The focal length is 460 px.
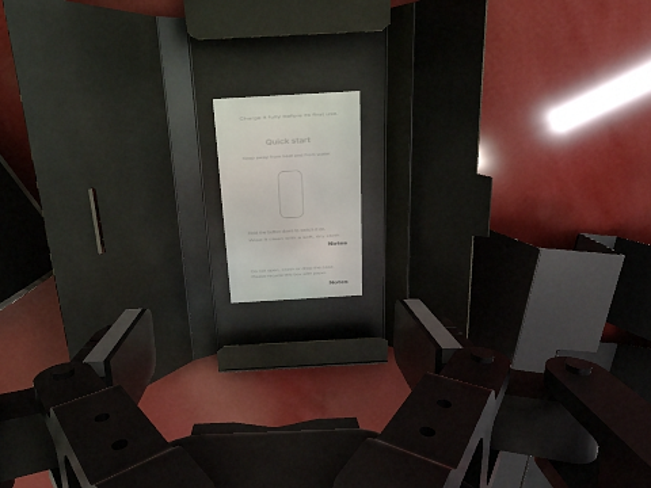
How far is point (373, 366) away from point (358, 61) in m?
0.164

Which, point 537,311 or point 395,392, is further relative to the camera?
point 395,392

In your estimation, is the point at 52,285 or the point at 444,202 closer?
the point at 444,202

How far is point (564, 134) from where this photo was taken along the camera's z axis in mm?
242

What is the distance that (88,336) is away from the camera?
0.621 ft

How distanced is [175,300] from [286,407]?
3.70 inches

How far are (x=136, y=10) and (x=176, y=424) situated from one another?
0.729 ft

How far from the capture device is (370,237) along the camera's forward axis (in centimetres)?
24.3

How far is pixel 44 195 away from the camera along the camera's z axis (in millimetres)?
167

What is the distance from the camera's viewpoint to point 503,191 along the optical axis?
0.809ft

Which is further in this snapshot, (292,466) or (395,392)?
(395,392)

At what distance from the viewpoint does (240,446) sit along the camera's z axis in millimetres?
77

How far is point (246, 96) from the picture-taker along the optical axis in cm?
21.8

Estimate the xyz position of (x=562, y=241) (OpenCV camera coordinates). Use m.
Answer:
(0.126, -0.001, 0.257)

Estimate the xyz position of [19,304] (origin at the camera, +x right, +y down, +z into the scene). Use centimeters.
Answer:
(-16.5, 3.3, 23.2)

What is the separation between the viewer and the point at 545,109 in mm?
238

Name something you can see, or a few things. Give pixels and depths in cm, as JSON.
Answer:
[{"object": "white leaflet", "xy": [286, 225], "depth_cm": 23.4}]

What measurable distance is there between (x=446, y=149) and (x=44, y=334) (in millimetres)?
229
